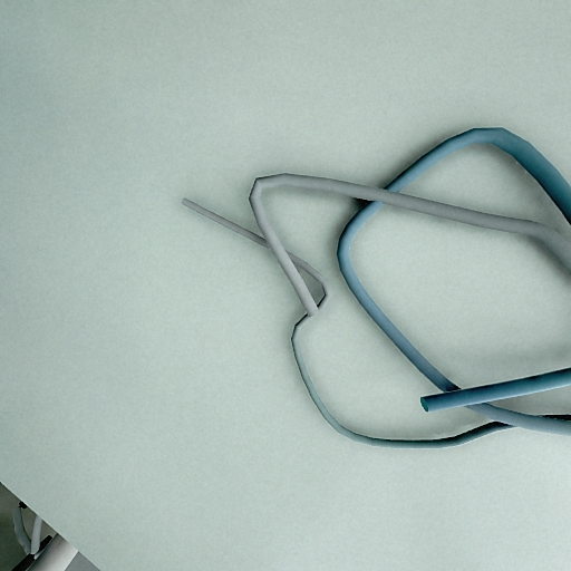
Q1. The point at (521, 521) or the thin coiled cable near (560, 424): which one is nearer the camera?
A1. the thin coiled cable near (560, 424)

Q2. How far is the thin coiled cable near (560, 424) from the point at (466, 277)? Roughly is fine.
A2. 0.08 m

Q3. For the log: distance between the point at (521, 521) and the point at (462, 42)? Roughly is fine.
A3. 0.25 m

